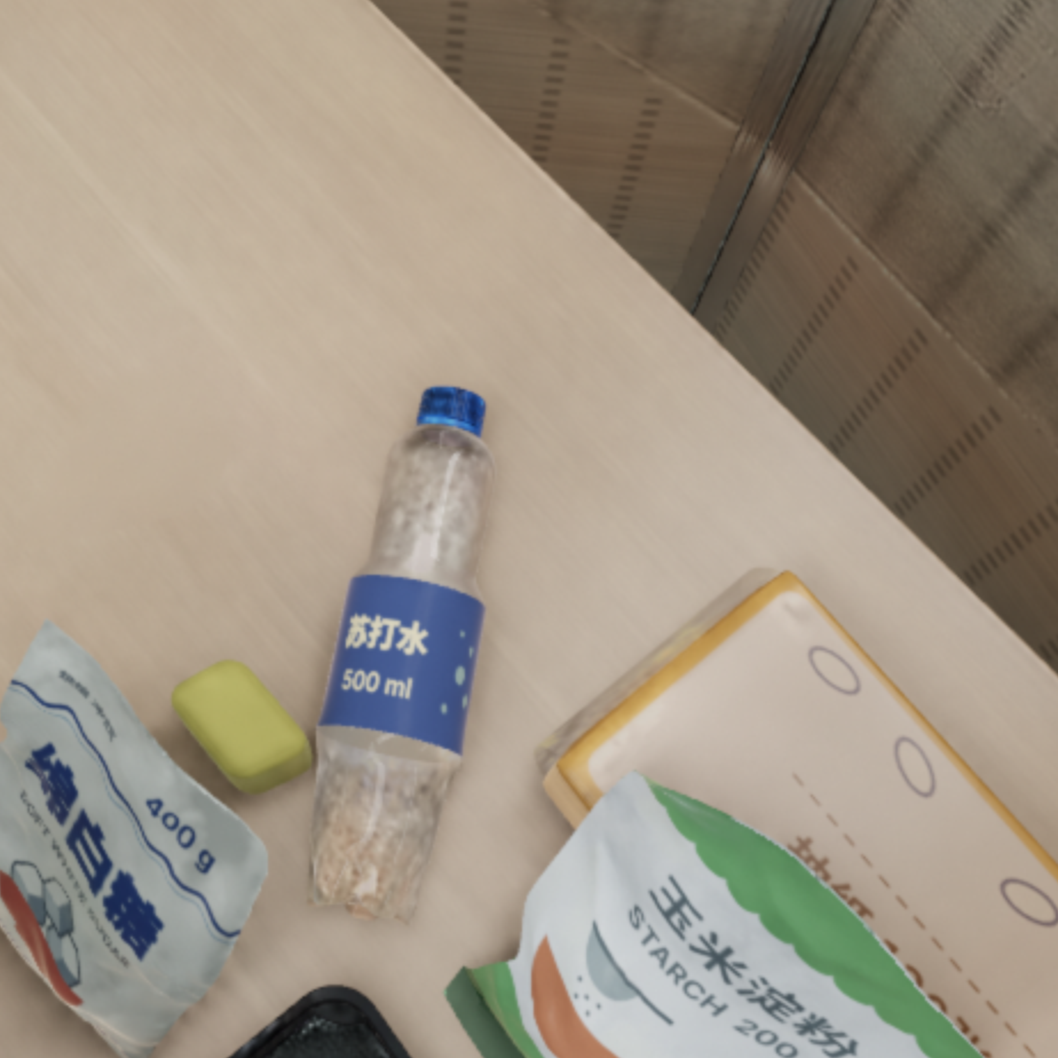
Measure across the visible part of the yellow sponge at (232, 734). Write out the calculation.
Physical span ≈ 3.5 cm
Edge pixels: (208, 754), (277, 699)
Span in the image = sqrt((277 - 208)^2 + (754 - 699)^2) = 88 px
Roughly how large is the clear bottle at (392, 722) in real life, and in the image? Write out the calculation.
Physical span ≈ 20.7 cm
Edge pixels: (360, 918), (442, 423)
Span in the image = sqrt((442 - 360)^2 + (918 - 423)^2) = 502 px
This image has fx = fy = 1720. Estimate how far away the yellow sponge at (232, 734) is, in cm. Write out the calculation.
Depth = focal length * physical span / span in the image = 1720 * 3.5 / 88 = 68.4 cm
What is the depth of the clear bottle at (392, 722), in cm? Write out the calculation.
Depth = focal length * physical span / span in the image = 1720 * 20.7 / 502 = 70.9 cm
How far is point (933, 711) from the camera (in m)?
0.745
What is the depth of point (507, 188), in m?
0.847
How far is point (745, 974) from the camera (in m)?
0.601
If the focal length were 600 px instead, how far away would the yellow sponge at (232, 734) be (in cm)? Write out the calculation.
Depth = focal length * physical span / span in the image = 600 * 3.5 / 88 = 23.9 cm
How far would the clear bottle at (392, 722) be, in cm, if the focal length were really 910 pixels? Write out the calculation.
Depth = focal length * physical span / span in the image = 910 * 20.7 / 502 = 37.5 cm
